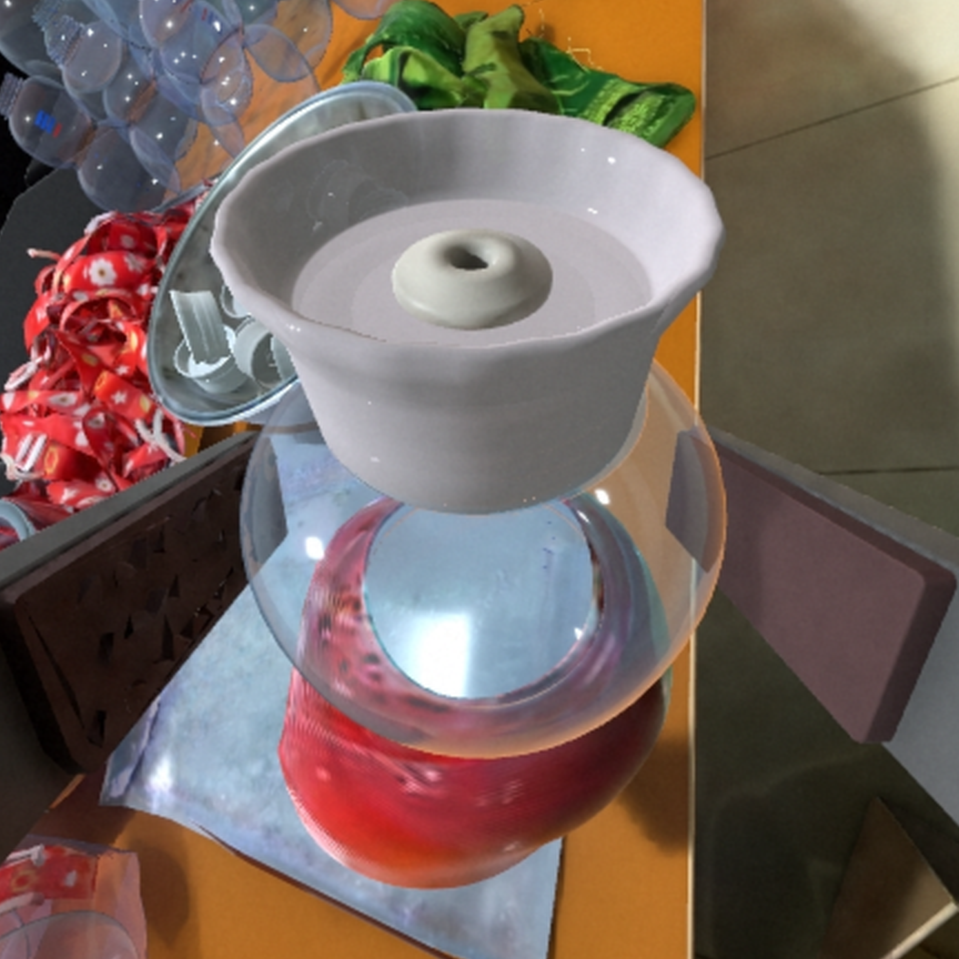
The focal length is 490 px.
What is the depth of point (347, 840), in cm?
12.0
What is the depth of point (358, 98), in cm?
32.8
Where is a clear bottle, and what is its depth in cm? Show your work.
Pixel: (647, 538)
Opposite edges: (246, 576), (723, 549)
Size in the image = sqrt((723 - 246)^2 + (576 - 549)^2) = 478 px
Real size: about 6.1 cm
Depth = focal length * real size / size in the image = 490 * 6.1 / 478 = 6.3 cm
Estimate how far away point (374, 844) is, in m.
0.112
